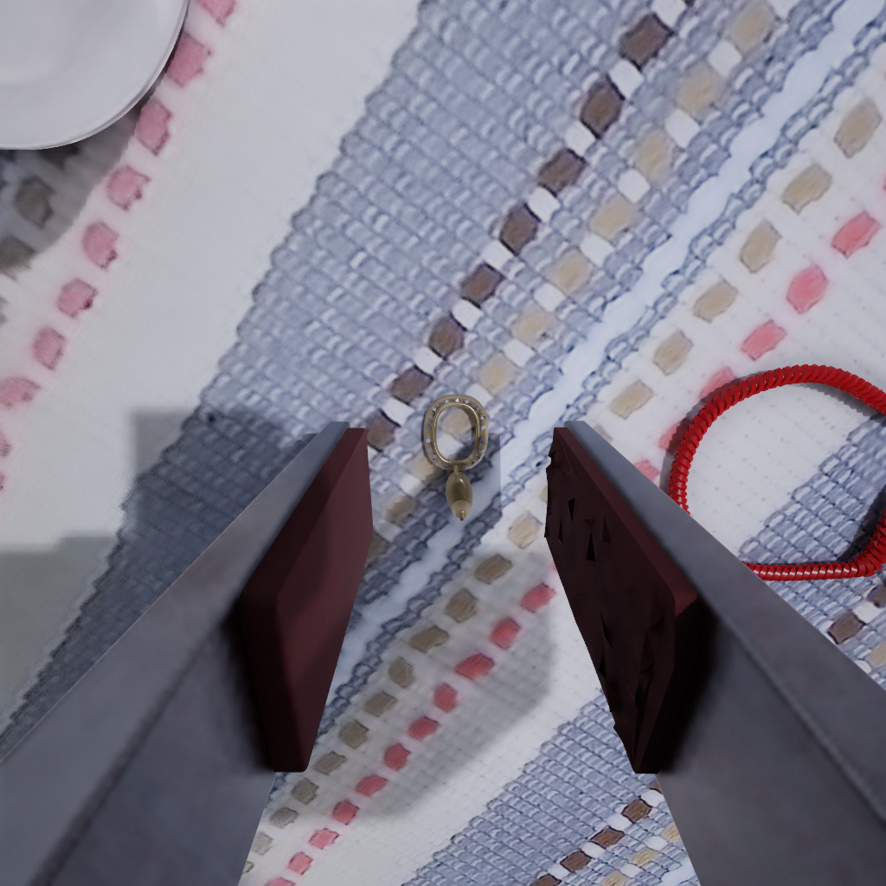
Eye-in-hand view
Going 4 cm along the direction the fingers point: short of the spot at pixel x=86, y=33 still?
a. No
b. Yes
a

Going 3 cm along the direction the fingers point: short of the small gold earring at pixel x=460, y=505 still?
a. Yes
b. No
b

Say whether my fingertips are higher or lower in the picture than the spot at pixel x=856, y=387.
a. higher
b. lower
b

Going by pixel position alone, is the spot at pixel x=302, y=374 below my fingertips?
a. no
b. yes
a

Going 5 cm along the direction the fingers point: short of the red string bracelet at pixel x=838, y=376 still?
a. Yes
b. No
b

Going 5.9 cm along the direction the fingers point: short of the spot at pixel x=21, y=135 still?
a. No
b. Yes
a

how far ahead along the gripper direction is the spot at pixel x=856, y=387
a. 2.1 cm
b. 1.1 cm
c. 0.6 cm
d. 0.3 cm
a

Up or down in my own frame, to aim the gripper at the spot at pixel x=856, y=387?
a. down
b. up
b

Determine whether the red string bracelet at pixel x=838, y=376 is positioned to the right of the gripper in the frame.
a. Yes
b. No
a

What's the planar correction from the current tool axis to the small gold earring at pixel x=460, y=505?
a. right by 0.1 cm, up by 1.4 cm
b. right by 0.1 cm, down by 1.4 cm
b

